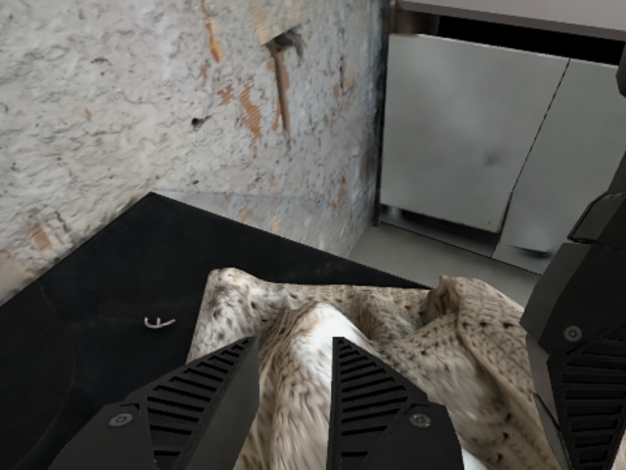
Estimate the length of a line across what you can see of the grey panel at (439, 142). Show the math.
Actual size ≈ 39.9 cm
Edges: (383, 133), (526, 156)
Size in pixels = √((526 − 383)² + (156 − 133)²) = 145 px
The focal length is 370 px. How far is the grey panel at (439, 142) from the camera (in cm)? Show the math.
Depth = focal length × actual size / size in pixels = 370 × 39.9 / 145 = 101.8 cm
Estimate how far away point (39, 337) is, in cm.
31.9
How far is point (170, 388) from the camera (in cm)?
10.1
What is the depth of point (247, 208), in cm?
67.0
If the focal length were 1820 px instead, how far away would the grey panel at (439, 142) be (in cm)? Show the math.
Depth = focal length × actual size / size in pixels = 1820 × 39.9 / 145 = 500.8 cm
